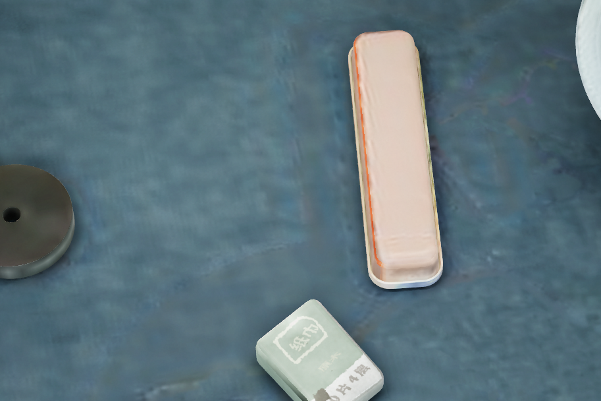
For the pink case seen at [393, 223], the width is 0.05 m.
